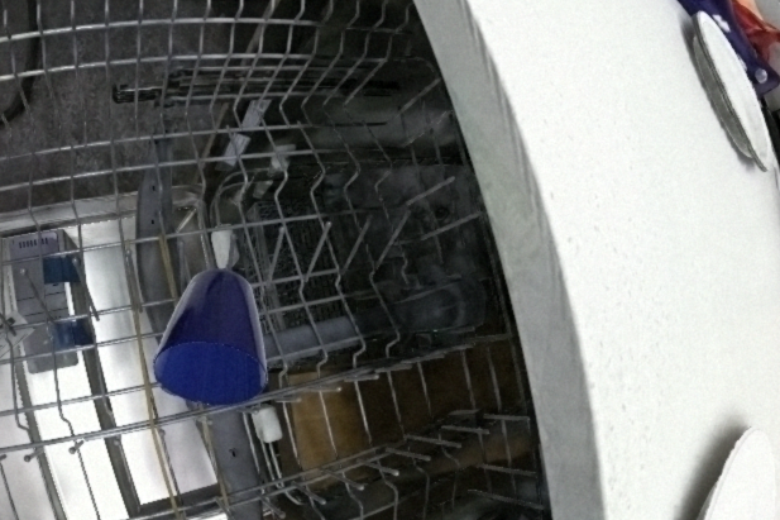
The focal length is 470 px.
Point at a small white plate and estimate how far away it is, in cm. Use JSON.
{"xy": [746, 117], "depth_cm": 32.0}
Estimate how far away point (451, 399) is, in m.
0.745
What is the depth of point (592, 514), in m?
0.138
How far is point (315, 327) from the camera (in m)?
0.390
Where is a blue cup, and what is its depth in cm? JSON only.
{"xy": [215, 359], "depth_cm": 34.6}
